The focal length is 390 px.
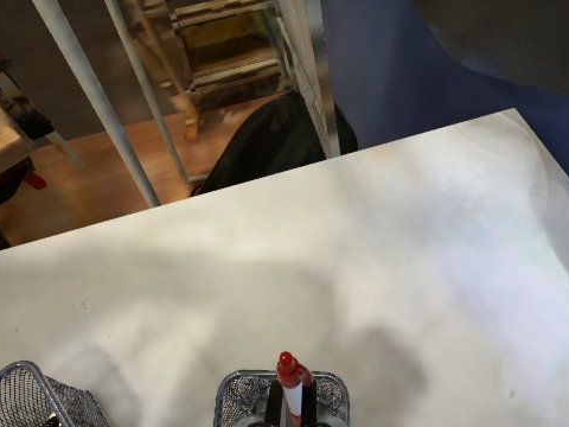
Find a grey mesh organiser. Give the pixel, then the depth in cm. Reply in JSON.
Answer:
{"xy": [93, 414], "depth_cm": 36.6}

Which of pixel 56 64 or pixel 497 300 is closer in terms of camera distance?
pixel 497 300

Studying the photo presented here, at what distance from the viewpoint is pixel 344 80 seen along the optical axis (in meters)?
1.25

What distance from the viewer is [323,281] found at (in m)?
0.44

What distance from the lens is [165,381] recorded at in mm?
407

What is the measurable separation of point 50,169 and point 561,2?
158.8 cm

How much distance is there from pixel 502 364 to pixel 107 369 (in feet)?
1.34

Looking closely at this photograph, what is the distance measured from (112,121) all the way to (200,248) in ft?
0.76

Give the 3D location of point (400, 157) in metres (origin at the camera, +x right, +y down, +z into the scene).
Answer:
(0.157, -0.076, 0.518)

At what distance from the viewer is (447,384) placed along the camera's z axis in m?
0.38

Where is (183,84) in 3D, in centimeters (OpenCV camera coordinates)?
(-41.5, -53.1, 164.1)

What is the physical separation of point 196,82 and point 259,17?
1.603ft

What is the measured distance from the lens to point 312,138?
40.43 inches

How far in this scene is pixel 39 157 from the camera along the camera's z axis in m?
1.51

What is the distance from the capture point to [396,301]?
427 millimetres

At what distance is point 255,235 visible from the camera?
47.8cm

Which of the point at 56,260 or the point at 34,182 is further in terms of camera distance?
the point at 34,182

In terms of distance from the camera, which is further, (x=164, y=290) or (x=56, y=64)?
(x=56, y=64)
